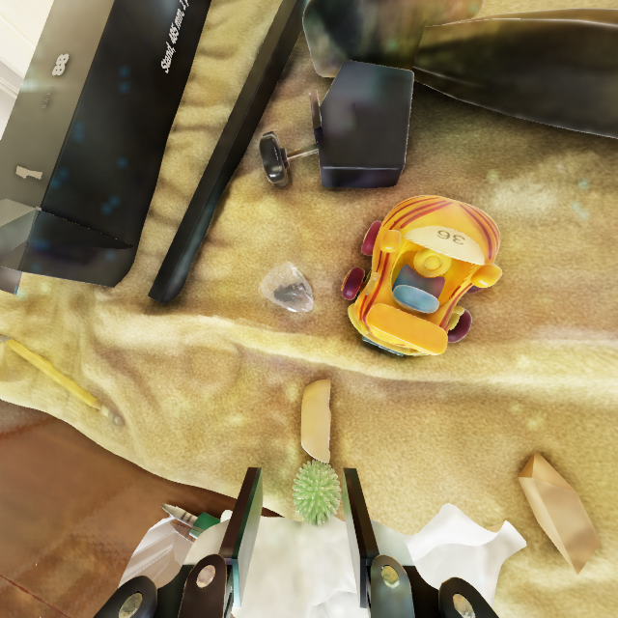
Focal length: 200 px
Test: the curved tan strip at (316, 439) width greater than 1 centimeter? Yes or no?
yes
Find the distance between the yellow pencil at (76, 391) and the curved tan strip at (316, 439). (Unit: cm)
25.4
From the camera's point of view, which is nearer: the yellow pencil at (76, 391) or the curved tan strip at (316, 439)?
curved tan strip
